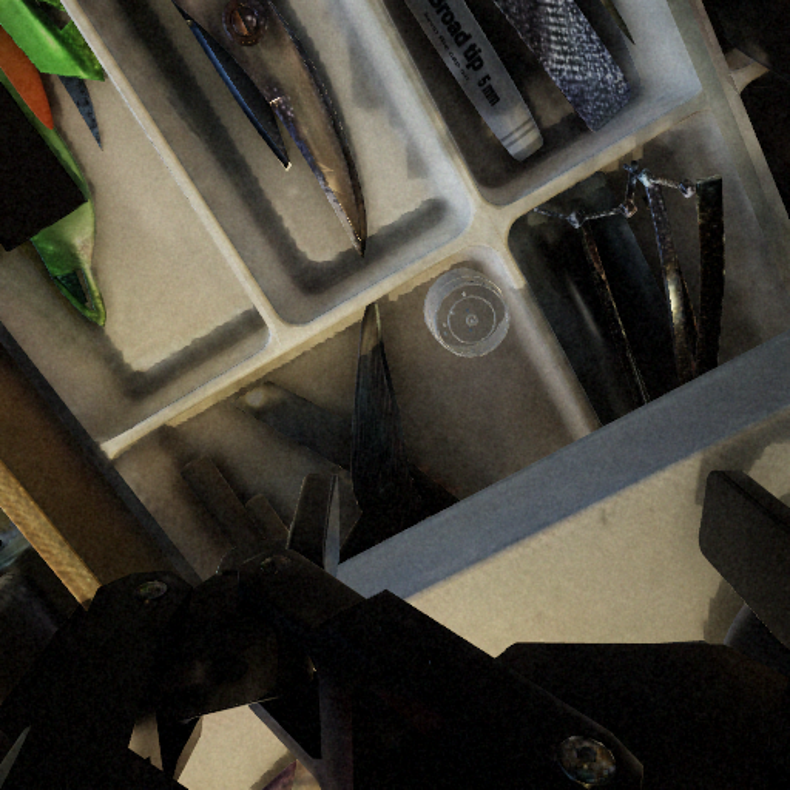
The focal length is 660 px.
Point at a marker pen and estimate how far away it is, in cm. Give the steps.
Location: (485, 90)
Edges: (459, 83), (498, 58)
Size in the image = sqrt((498 - 459)^2 + (83 - 58)^2) = 46 px
Real size: about 1.7 cm
Depth = focal length * real size / size in the image = 660 * 1.7 / 46 = 24.4 cm
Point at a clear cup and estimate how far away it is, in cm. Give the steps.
Location: (479, 324)
Edges: (438, 341), (495, 284)
Size in the image = sqrt((495 - 438)^2 + (341 - 284)^2) = 81 px
Real size: about 3.3 cm
Depth = focal length * real size / size in the image = 660 * 3.3 / 81 = 26.9 cm
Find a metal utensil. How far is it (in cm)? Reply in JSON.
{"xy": [710, 215], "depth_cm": 23.8}
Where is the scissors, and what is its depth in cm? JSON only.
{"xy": [250, 39], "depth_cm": 25.7}
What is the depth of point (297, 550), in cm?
11.6
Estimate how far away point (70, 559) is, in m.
0.246
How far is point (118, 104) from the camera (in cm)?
27.9
